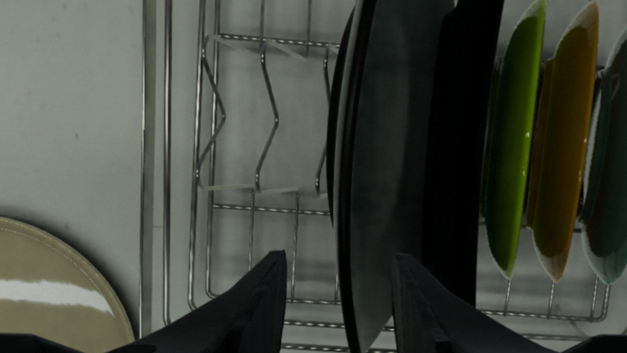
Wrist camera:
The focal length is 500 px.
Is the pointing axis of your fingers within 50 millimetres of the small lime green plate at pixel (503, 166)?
no
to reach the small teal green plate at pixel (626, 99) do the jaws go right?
yes
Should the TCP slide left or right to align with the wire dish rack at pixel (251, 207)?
Measured against the claw, the wire dish rack at pixel (251, 207) lies left.
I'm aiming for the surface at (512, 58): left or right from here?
The surface at (512, 58) is positioned to the gripper's right.
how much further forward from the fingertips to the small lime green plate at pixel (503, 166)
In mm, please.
In the gripper's forward direction, the gap from the tips to the small lime green plate at pixel (503, 166) measures 74 millimetres.
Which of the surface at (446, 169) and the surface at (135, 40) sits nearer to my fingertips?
Between the surface at (446, 169) and the surface at (135, 40), the closer to the fingers is the surface at (446, 169).
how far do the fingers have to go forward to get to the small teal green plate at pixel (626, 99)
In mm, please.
Projected onto the approach axis, the distance from the fingertips to the small teal green plate at pixel (626, 99) comes to 103 millimetres.
